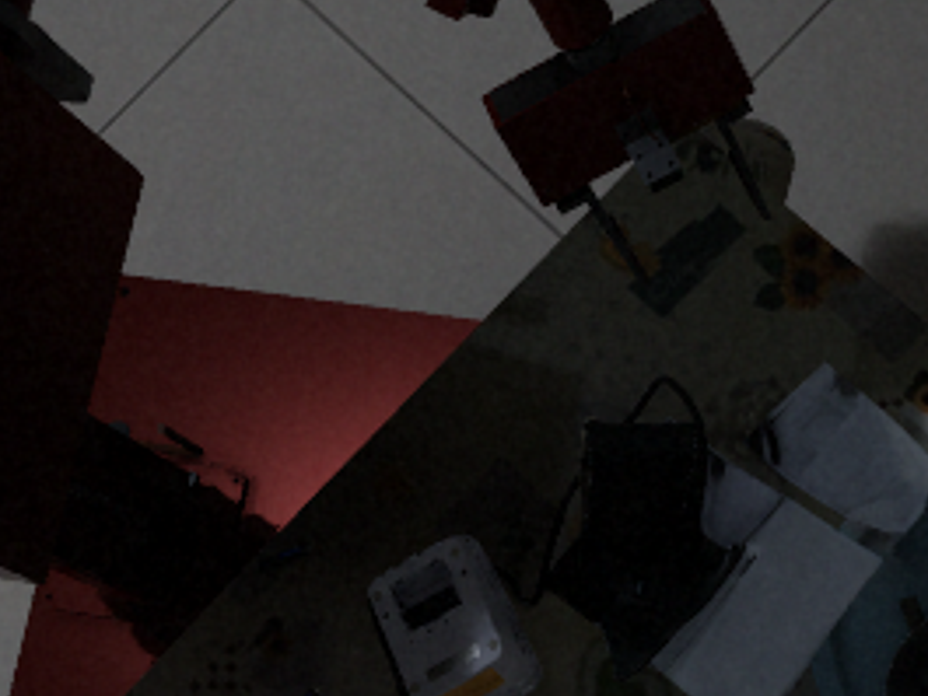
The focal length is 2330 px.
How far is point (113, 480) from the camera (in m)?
2.281
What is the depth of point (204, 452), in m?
2.427
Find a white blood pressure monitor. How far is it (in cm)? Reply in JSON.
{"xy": [471, 687], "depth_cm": 174.8}
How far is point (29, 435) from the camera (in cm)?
156.2
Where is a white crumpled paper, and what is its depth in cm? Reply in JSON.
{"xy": [835, 463], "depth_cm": 177.2}
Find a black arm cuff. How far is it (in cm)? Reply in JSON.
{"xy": [618, 568], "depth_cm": 171.1}
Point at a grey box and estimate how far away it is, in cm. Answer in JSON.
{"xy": [796, 571], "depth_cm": 165.5}
